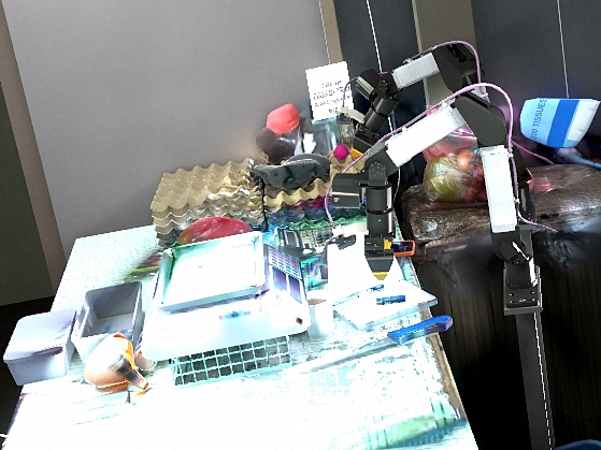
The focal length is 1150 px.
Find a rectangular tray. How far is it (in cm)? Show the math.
Location: (218, 279)
Edges: (155, 282), (263, 260)
Apparent span = sqrt((263 - 155)**2 + (282 - 260)**2) = 110 px
Real span ~ 22.1 cm
Distance = focal length * real span / apparent span = 1150 * 22.1 / 110 = 231.0 cm
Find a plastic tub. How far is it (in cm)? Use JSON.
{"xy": [47, 348], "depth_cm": 244.5}
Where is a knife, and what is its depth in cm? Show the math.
Location: (437, 325)
Edges: (298, 371), (452, 320)
Apparent span = sqrt((452 - 298)**2 + (371 - 320)**2) = 162 px
Real span ~ 34.2 cm
Distance = focal length * real span / apparent span = 1150 * 34.2 / 162 = 242.8 cm
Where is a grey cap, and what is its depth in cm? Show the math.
Location: (306, 163)
Edges: (263, 181), (330, 162)
Apparent span = sqrt((330 - 263)**2 + (181 - 162)**2) = 70 px
Real span ~ 20.1 cm
Distance = focal length * real span / apparent span = 1150 * 20.1 / 70 = 330.2 cm
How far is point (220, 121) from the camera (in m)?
3.313
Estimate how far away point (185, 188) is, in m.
3.185
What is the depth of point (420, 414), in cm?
211.8
